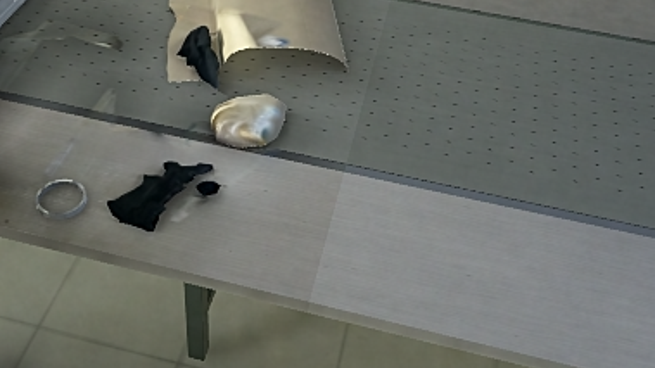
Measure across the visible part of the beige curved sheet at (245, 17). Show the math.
Real size ≈ 36.2 cm
Edges: (174, 24), (333, 10)
Size in pixels = sqrt((333 - 174)^2 + (24 - 10)^2) = 160 px
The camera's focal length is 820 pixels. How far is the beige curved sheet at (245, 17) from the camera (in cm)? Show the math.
Depth = focal length * real size / size in pixels = 820 * 36.2 / 160 = 185.5 cm
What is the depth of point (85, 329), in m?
2.202
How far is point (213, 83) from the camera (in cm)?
169.7
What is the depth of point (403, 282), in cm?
134.6
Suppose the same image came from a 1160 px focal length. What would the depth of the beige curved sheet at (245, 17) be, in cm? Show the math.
Depth = focal length * real size / size in pixels = 1160 * 36.2 / 160 = 262.4 cm
